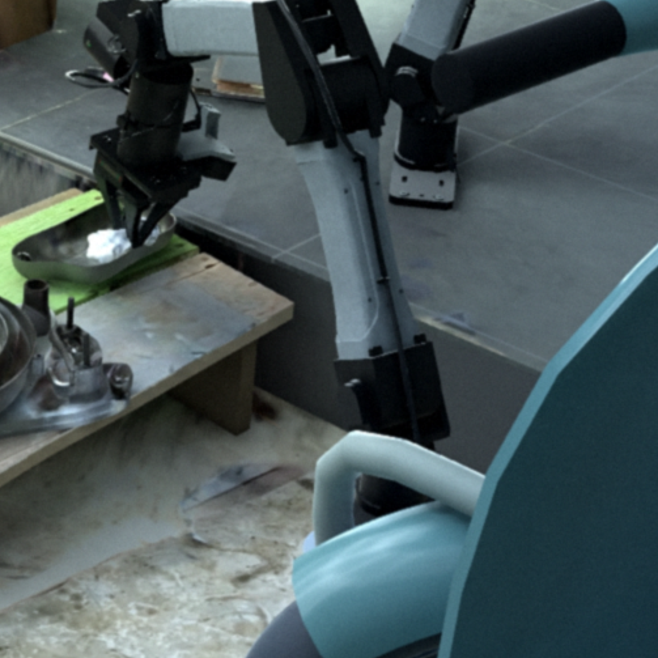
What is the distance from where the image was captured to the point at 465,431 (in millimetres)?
2938

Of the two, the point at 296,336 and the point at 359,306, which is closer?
the point at 359,306

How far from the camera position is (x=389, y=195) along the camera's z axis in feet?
10.375

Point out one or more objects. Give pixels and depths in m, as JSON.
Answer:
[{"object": "white cloth rag", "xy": [106, 253], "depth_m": 2.876}]

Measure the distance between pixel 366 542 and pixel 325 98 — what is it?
18.03 inches

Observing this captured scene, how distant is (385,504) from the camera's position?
259.7 centimetres

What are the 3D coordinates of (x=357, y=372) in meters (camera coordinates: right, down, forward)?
(0.025, 0.038, 2.569)

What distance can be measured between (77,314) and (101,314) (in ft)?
0.077

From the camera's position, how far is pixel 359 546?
2.185m

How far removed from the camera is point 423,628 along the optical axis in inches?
85.10

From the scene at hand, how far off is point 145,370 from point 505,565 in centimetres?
106.9

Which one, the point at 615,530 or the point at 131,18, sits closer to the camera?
the point at 615,530

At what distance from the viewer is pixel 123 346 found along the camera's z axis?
9.444ft

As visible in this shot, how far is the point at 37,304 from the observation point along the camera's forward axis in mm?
2833

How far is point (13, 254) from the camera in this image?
9.716 ft

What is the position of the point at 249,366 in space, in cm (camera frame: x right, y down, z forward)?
(-8.1, 3.9, 298.3)

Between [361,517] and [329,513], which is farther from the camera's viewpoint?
[361,517]

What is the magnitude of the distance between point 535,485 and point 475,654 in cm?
12.3
